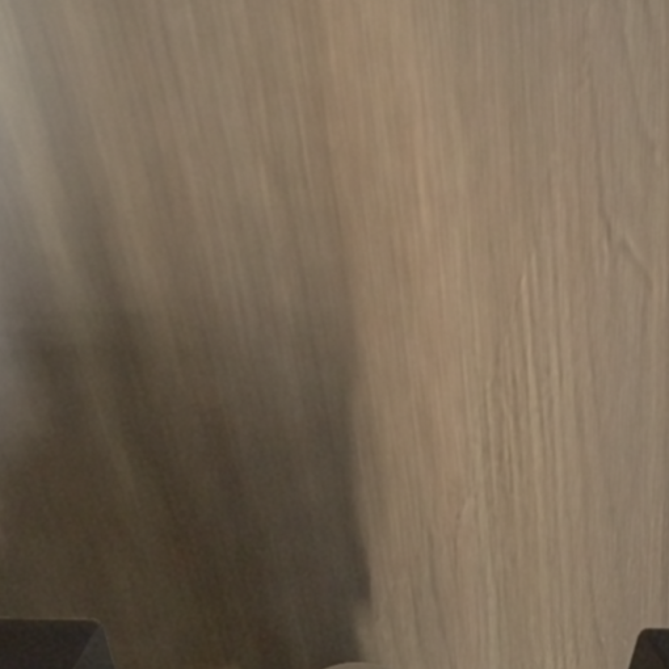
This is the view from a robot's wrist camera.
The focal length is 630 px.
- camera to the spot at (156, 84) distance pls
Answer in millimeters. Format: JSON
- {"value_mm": 113}
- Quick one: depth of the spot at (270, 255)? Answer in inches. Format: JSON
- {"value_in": 5.3}
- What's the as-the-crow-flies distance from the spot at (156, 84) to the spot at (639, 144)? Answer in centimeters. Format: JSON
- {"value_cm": 14.1}
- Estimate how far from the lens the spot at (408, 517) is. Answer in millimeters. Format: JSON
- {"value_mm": 178}
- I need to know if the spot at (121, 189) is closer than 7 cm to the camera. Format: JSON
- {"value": false}
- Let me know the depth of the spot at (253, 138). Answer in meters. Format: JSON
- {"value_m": 0.125}
